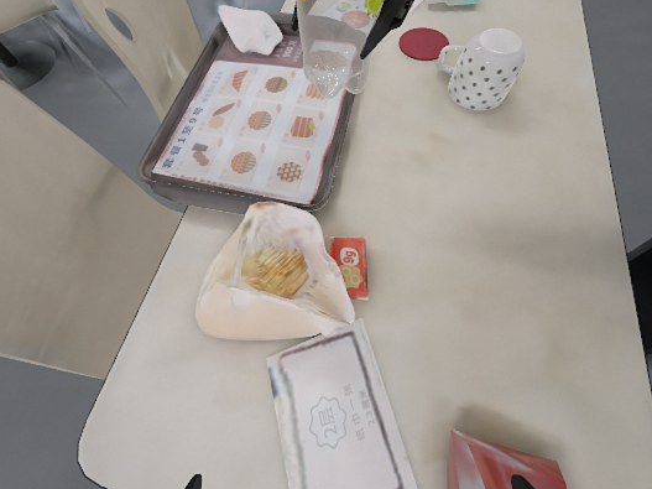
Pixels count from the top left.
lens-to-brown food tray at pixel (156, 182) distance (cm) ... 44.0
lens-to-surface at (108, 199) distance (cm) ... 60.8
lens-to-cream food wrapper at pixel (261, 315) distance (cm) ... 32.9
lens-to-white napkin at pixel (240, 30) distance (cm) ... 56.1
lens-to-printed tray liner at pixel (254, 114) distance (cm) ... 50.8
